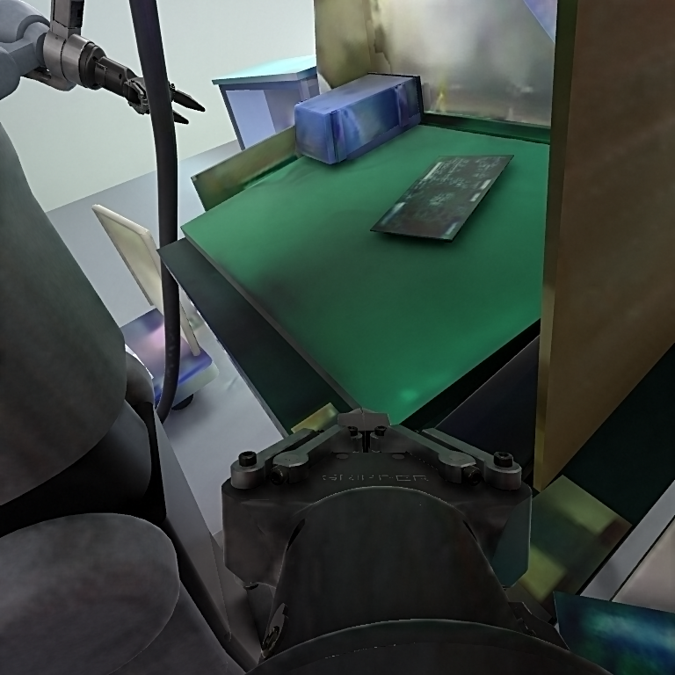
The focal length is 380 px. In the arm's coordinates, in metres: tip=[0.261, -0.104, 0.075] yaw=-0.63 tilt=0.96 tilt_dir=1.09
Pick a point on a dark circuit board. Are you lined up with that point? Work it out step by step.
Dark circuit board: at (452, 199)
Where the gripper would land if it went straight down: (373, 462)
Offset right in the picture ~ 0.115 m
Offset up in the picture ~ 0.289 m
Picture right, in the arm's axes = (cos(yaw), sin(yaw)) = (cos(-0.63), sin(-0.63)) = (0.808, -0.589)
Picture up, in the arm's axes = (-sin(yaw), cos(yaw)) = (0.589, 0.808)
Move = offset right * picture right + offset up * picture up = 0.115 * (0.808, -0.589) + 0.289 * (0.589, 0.808) = (0.263, 0.166) m
Goal = tip + move = (0.261, -0.104) + (0.263, 0.166) = (0.524, 0.062) m
Distance to move = sqrt(0.263**2 + 0.166**2) = 0.311 m
Lined up (within 0.02 m)? 0.311 >= 0.02, so no
